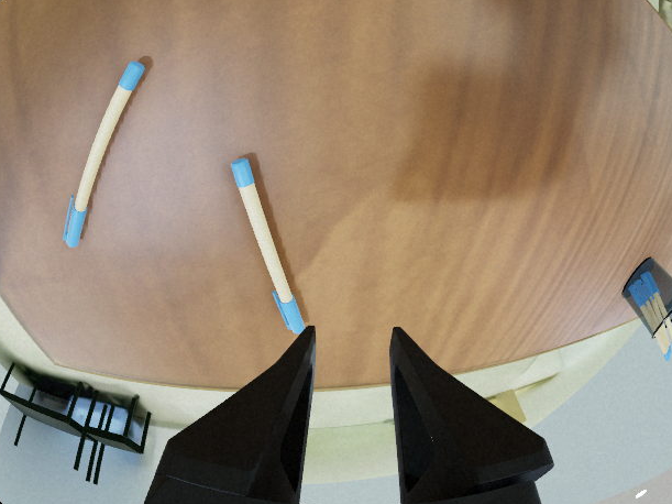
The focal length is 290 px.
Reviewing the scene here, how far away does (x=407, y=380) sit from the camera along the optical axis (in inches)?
3.26

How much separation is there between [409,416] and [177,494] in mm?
80

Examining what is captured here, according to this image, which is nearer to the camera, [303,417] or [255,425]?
[255,425]

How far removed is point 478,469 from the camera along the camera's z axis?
3.6 centimetres

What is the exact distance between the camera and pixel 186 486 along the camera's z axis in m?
0.033

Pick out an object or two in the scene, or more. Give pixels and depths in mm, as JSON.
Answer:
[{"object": "blue capped beige pen", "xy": [109, 120], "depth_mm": 113}, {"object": "pen holder", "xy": [661, 298], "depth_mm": 213}]

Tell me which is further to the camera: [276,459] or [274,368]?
[274,368]

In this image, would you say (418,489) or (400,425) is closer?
(418,489)

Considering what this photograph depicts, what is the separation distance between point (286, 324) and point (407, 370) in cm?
15.3

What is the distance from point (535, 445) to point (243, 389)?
2.60 inches

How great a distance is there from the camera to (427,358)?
0.082 metres

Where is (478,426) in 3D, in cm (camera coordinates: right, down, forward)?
(2.9, 3.6, 4.8)

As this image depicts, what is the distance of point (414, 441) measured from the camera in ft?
0.273

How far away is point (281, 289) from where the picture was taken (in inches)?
7.64

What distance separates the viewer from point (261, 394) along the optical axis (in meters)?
0.062

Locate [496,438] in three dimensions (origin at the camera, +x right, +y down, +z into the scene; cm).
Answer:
(3.1, 3.7, 4.3)

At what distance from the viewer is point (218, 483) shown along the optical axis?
35 millimetres

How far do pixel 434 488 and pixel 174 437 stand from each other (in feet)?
0.191
